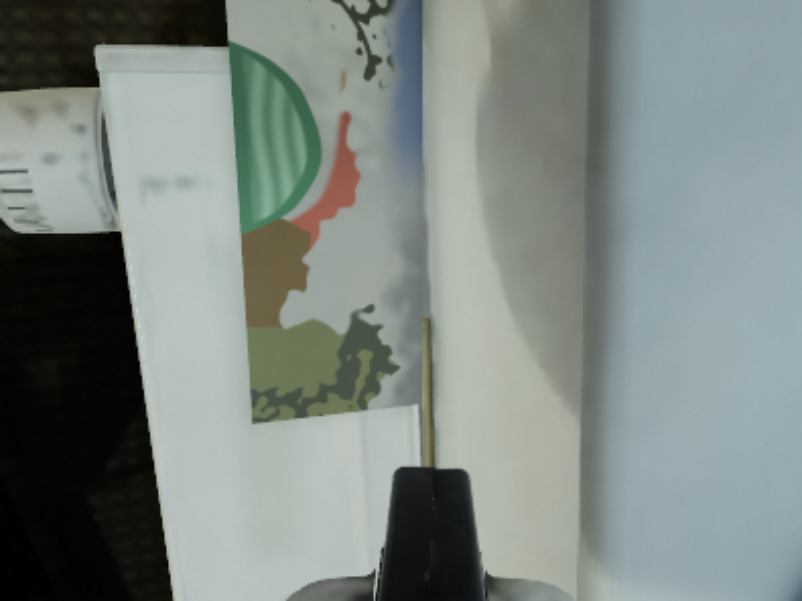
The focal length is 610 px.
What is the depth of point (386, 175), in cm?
25.9
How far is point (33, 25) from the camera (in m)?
0.72
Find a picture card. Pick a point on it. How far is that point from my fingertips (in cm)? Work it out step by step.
Where the fingertips would meet: at (432, 521), depth: about 10.3 cm
Picture card: at (350, 266), depth: about 26.2 cm
Ahead = object depth - fingertip depth = 26.2 - 10.3 = 15.9 cm
Right of the fingertips: about -3.5 cm
Down from the fingertips: about -5.2 cm
Total distance = sqrt(ahead^2 + right^2 + down^2) = sqrt(15.9^2 + (-3.5)^2 + (-5.2)^2) = 17.1 cm
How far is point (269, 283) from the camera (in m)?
0.25
